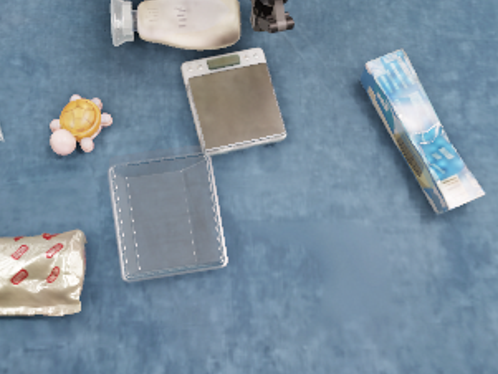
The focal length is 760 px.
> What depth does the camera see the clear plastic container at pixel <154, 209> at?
859 millimetres
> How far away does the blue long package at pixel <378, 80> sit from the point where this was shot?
889 millimetres
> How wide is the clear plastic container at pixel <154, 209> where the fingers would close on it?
119 millimetres
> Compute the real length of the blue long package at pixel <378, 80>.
201 millimetres
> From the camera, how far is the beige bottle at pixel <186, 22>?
896 millimetres
